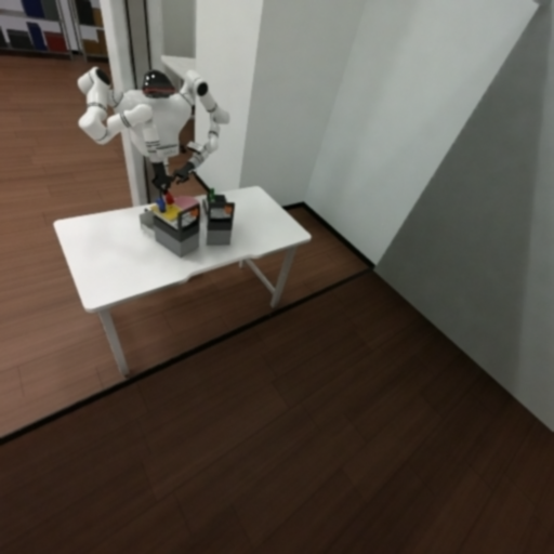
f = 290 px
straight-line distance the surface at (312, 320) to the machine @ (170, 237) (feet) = 4.3
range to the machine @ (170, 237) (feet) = 4.5
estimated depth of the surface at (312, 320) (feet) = 7.5
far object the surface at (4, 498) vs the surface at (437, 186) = surface at (437, 186)
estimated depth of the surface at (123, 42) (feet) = 4.3
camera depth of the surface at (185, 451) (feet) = 5.0
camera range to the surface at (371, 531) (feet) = 4.8
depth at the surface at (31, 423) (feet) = 4.6
